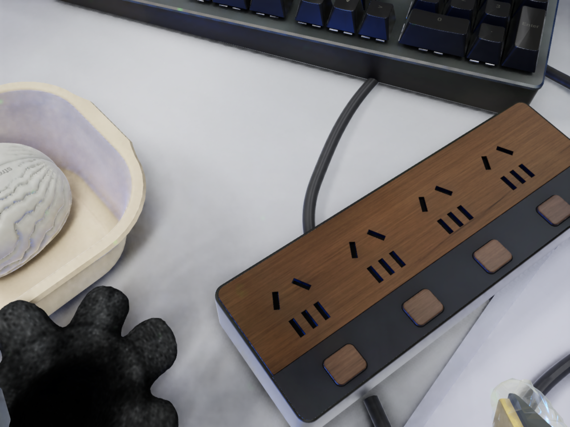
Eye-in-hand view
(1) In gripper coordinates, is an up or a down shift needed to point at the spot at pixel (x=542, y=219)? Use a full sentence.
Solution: For pointing at the spot at pixel (x=542, y=219), the required vertical shift in gripper coordinates is down.
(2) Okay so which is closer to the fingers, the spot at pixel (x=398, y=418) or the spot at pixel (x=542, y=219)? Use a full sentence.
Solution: Of the spot at pixel (x=398, y=418) and the spot at pixel (x=542, y=219), the one with less distance to the fingertips is the spot at pixel (x=398, y=418).
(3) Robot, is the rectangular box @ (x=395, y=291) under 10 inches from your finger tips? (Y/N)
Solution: Y
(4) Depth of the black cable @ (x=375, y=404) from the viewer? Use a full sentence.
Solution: The distance from the camera to the black cable @ (x=375, y=404) is 9.9 inches.
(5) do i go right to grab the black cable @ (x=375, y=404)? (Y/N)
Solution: Y
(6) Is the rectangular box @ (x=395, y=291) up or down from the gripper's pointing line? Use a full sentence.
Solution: In the tool frame, pointing straight at the rectangular box @ (x=395, y=291) requires the gripper to move down.
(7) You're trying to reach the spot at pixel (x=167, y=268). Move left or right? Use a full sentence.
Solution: With the gripper as reference, the spot at pixel (x=167, y=268) sits to the left.
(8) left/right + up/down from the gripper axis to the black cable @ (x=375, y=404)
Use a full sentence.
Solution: To center the black cable @ (x=375, y=404) on the tool axis, the gripper moves 1.8 inches right and 4.3 inches down.
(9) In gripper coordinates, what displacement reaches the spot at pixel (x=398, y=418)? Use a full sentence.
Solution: The fingertips will meet the spot at pixel (x=398, y=418) after a gripper-frame move of 2.2 inches right, 4.7 inches down and 4.2 inches forward.
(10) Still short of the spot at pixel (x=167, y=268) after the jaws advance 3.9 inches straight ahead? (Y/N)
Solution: Y
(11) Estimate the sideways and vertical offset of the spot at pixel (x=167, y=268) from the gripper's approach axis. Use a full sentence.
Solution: The alignment correction needed for the spot at pixel (x=167, y=268) in gripper coordinates is 2.1 inches left and 3.2 inches down.
